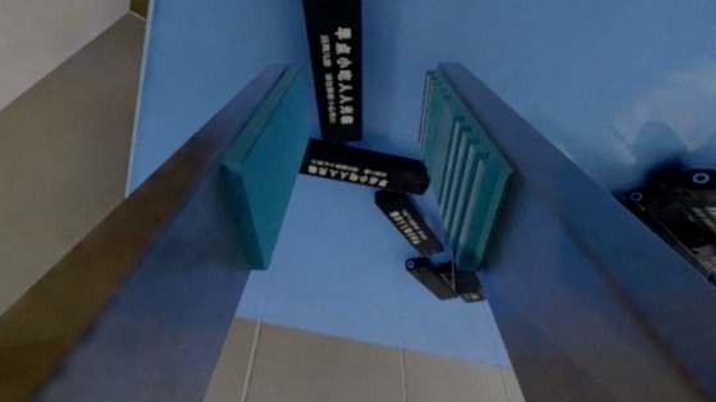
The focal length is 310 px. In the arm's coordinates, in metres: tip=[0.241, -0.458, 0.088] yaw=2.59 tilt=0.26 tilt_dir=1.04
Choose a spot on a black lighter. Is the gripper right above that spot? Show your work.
Black lighter: pixel (338, 14)
Where the gripper would land: (362, 40)
Error right in the picture ~ -0.009 m
Error up in the picture ~ 0.010 m
Picture right, in the arm's axes = (cos(yaw), sin(yaw)) = (cos(2.59), sin(2.59)) = (-0.852, 0.524)
Picture up, in the arm's axes = (-sin(yaw), cos(yaw)) = (-0.524, -0.852)
Move = error right * picture right + error up * picture up = -0.009 * (-0.852, 0.524) + 0.010 * (-0.524, -0.852) = (0.002, -0.013) m
New position = tip + move = (0.241, -0.458) + (0.002, -0.013) = (0.243, -0.471) m
Length of the move = sqrt(0.002**2 + (-0.013)**2) = 0.013 m
Lined up (within 0.02 m)? 0.013 < 0.02, so yes
